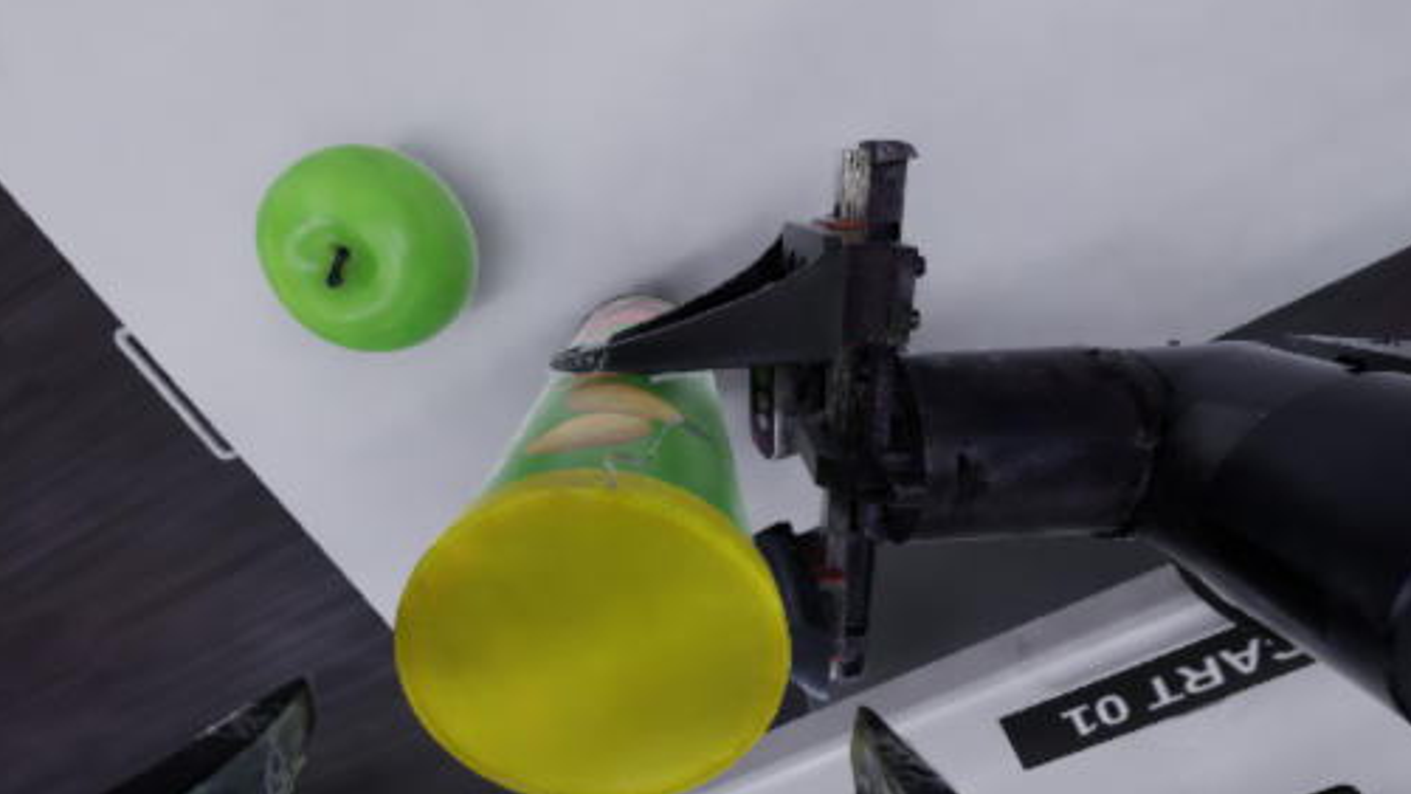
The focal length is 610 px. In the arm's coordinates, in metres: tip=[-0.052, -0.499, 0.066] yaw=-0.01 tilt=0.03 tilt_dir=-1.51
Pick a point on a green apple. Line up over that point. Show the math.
Green apple: pixel (361, 229)
Going straight down, the gripper lands at: (592, 670)
Error right in the picture: about -0.098 m
Error up in the picture: about 0.063 m
Picture right, in the arm's axes = (cos(yaw), sin(yaw)) = (cos(-0.01), sin(-0.01)) = (1.000, -0.010)
Picture up, in the arm's axes = (-sin(yaw), cos(yaw)) = (0.010, 1.000)
Move = error right * picture right + error up * picture up = -0.098 * (1.000, -0.010) + 0.063 * (0.010, 1.000) = (-0.097, 0.064) m
Goal = tip + move = (-0.052, -0.499) + (-0.097, 0.064) = (-0.149, -0.435) m
Length of the move = sqrt((-0.097)^2 + 0.064^2) = 0.116 m
Already lined up (within 0.02 m)? 0.116 >= 0.02, so no
